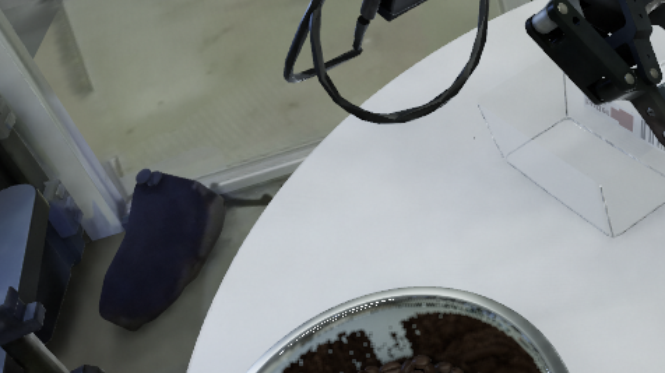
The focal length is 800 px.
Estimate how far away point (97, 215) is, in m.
1.934
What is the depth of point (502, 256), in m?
0.583
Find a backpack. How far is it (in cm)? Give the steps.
Pixel: (165, 260)
Endpoints: (139, 328), (186, 178)
Size in the image = sqrt((186 - 139)^2 + (328 - 178)^2) = 157 px
Physical size: about 32.6 cm
Depth = focal length * physical size / size in the image = 800 * 32.6 / 157 = 166.1 cm
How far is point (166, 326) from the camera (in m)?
1.676
